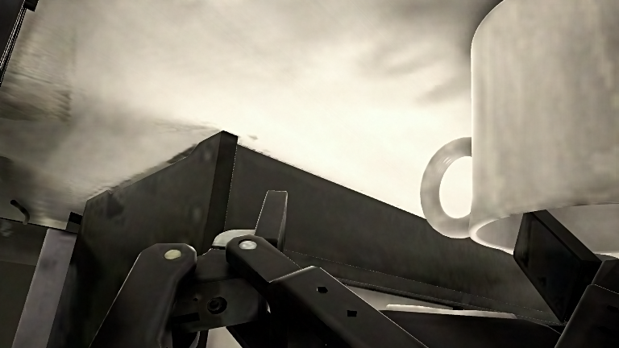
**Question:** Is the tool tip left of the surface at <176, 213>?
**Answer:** No.

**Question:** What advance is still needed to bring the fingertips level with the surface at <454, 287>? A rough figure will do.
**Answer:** 23 centimeters.

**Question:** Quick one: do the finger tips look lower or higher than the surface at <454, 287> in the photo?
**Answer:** Higher.

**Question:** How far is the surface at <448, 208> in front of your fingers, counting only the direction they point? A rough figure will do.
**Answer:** 21 centimeters.

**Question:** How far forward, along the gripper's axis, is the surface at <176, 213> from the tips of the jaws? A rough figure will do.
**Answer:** 10 centimeters.

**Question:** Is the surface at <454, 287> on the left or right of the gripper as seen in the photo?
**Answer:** Right.

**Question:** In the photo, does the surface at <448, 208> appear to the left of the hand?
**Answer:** No.

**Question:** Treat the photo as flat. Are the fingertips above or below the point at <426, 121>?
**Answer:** Below.

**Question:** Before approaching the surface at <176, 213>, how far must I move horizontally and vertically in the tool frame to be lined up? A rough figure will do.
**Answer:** 13 centimeters left, 6 centimeters down.

